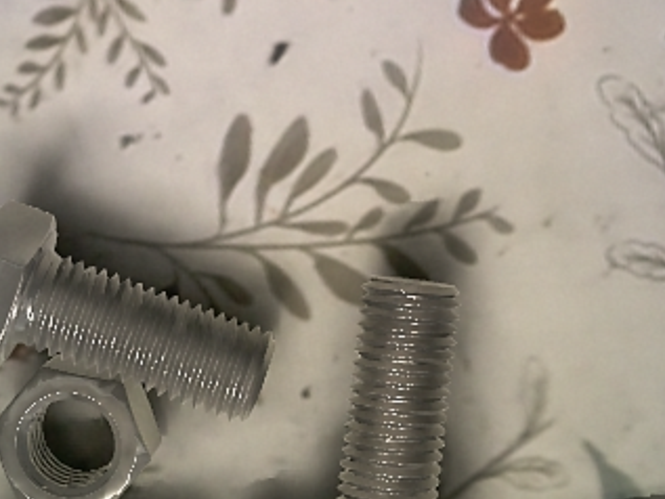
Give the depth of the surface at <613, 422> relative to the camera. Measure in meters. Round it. The surface at <613, 422> sits about 0.22 meters away.
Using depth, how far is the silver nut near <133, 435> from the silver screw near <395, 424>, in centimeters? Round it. About 4 centimeters, straight-line.
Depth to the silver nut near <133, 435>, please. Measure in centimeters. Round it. The depth is 21 centimeters.
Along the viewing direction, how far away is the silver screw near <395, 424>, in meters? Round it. Maybe 0.20 meters.
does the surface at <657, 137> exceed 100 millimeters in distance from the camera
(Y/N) Y
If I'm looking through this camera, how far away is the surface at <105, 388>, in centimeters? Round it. 21 centimeters, roughly.
